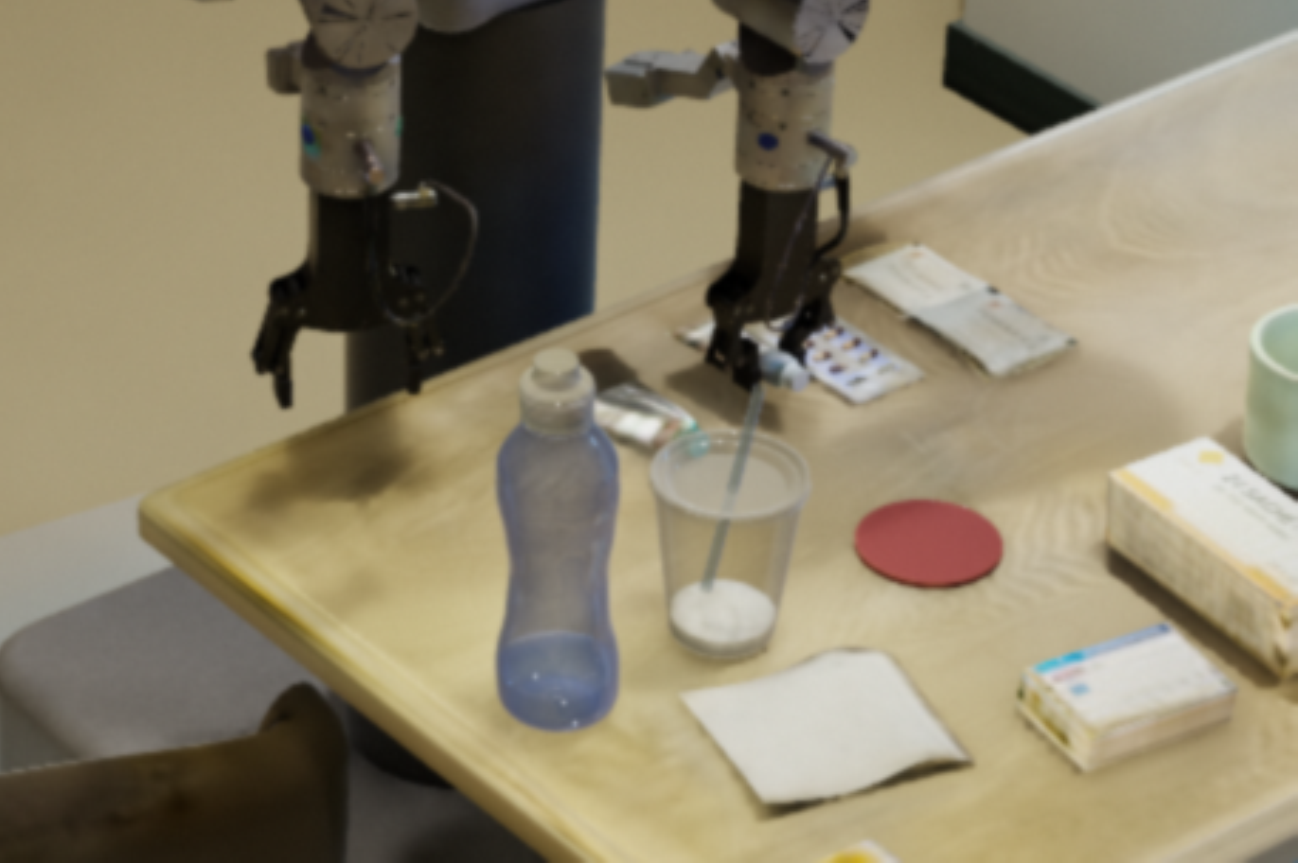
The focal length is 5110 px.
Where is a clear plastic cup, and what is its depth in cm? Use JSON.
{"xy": [702, 574], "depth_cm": 291.2}
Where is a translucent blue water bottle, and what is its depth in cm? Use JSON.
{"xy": [538, 484], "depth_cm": 279.1}
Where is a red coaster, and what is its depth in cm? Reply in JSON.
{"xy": [935, 563], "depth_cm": 302.7}
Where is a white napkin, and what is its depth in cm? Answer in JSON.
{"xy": [773, 722], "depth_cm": 288.8}
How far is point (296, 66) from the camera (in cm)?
297.3
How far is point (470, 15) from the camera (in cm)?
323.1
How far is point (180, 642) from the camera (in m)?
3.721
